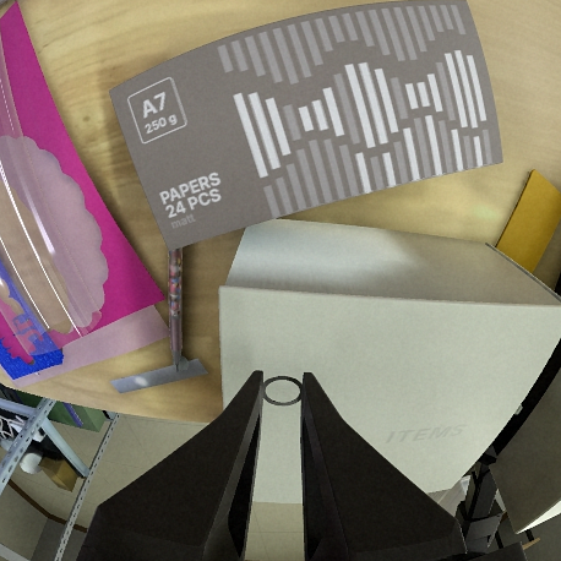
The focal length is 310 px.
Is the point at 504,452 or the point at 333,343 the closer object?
the point at 333,343

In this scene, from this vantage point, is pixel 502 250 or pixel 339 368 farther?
pixel 502 250

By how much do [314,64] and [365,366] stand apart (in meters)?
0.14

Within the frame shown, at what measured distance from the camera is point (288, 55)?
115 millimetres

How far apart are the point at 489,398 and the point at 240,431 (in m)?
0.16

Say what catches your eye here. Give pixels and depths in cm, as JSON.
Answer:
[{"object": "yellow flat slab", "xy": [539, 201], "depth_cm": 19.0}, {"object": "pink patterned pen", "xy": [174, 320], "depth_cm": 23.6}, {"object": "grey-brown paper box", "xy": [401, 63], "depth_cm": 11.4}, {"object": "blue glitter sheet", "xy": [4, 360], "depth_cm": 28.6}, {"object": "grey strip", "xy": [163, 375], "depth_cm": 27.7}, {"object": "magenta card sheet", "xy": [44, 116], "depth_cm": 16.6}]

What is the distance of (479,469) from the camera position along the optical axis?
0.49 m

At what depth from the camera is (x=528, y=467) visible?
0.21 metres

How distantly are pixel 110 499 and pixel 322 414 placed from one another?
0.175ft

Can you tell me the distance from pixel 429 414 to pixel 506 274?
95 mm

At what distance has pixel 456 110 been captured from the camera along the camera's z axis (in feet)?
0.40

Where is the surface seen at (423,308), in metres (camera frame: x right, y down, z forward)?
(0.058, 0.012, 0.119)

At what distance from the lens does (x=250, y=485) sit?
0.08m

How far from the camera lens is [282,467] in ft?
0.57

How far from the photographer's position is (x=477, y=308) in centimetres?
11.9

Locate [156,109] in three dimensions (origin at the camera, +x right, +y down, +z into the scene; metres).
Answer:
(-0.059, -0.081, 0.126)

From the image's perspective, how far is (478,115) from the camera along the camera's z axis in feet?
0.40

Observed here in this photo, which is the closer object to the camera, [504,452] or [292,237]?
[292,237]
